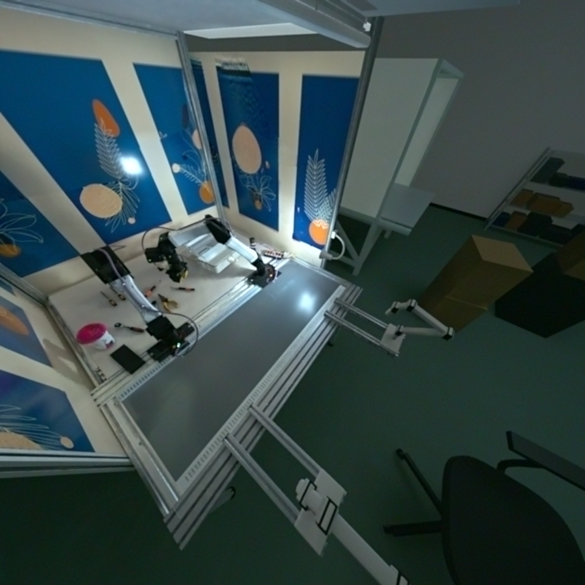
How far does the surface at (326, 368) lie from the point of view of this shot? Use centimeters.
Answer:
162.2 cm
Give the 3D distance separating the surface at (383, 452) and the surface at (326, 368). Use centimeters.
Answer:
63.9 cm
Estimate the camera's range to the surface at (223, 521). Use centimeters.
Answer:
103.2 cm
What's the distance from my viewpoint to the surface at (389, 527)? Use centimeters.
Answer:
101.3 cm
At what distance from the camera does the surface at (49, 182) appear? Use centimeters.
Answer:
87.0 cm
